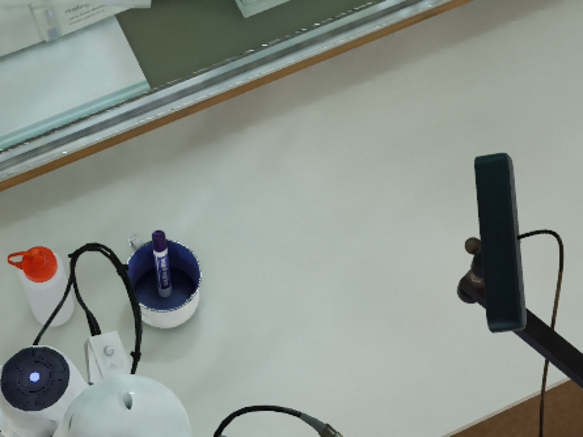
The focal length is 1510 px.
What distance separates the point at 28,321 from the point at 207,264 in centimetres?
24.1

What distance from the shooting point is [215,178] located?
2029 mm

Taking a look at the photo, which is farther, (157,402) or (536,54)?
(536,54)

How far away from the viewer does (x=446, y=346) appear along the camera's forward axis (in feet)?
6.418

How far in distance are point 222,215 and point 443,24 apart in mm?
426

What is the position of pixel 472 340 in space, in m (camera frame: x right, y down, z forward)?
(0.235, 0.159, 1.960)

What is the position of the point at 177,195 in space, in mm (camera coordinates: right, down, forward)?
(-152, -31, 2018)

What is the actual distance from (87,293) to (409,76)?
21.14 inches

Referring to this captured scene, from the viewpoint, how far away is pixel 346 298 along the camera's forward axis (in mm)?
1974

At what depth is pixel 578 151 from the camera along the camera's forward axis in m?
2.067

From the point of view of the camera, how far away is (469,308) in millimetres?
1977

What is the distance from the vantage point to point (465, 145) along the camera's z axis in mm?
2062

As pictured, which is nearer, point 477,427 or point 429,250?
point 429,250

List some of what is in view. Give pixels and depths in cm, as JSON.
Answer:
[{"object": "orange cap", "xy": [37, 268], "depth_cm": 179.0}, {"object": "purple marker", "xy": [164, 284], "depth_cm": 193.5}]

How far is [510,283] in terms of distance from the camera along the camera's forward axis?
1.414 m

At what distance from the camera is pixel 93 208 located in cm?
200.6

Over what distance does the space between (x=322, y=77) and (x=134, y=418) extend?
3.224 feet

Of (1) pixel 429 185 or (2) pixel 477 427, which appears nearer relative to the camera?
(1) pixel 429 185
